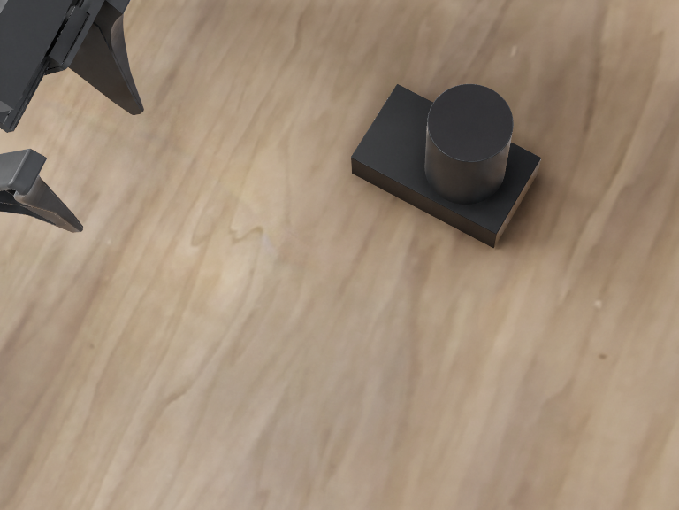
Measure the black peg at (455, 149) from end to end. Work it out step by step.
True size ~ 11.8 cm
Endpoints: (380, 109), (528, 188)
Size in the image = sqrt((528 - 380)**2 + (188 - 109)**2) = 168 px
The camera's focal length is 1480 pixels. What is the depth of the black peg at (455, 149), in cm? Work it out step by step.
Distance = focal length * true size / size in the image = 1480 * 11.8 / 168 = 104.0 cm
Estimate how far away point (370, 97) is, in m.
1.08
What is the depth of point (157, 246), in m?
1.05
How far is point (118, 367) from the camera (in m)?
1.02
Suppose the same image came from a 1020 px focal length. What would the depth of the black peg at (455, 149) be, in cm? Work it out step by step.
Distance = focal length * true size / size in the image = 1020 * 11.8 / 168 = 71.6 cm
